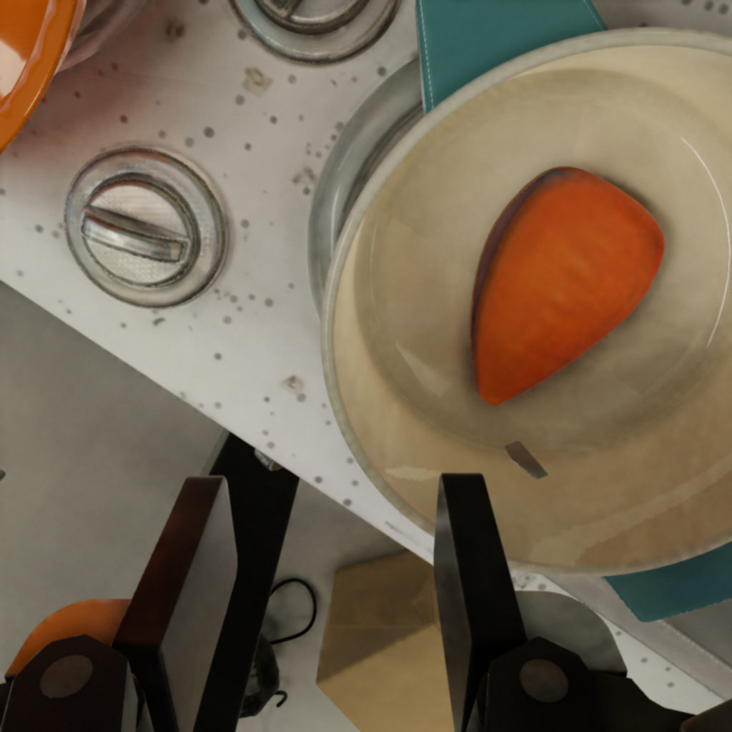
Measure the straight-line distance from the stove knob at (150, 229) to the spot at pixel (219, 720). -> Roughly 29.0 centimetres in a straight line.
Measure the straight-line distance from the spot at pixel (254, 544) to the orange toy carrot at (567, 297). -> Roughly 38.3 centimetres in a straight line.
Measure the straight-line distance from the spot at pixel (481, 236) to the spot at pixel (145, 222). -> Roughly 10.4 centimetres in a straight line.
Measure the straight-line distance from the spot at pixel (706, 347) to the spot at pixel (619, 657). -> Roughly 14.7 centimetres in a straight line.
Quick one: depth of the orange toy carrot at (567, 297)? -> Somewhere near 17.4 centimetres.
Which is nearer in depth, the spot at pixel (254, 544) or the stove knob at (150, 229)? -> The stove knob at (150, 229) is nearer.
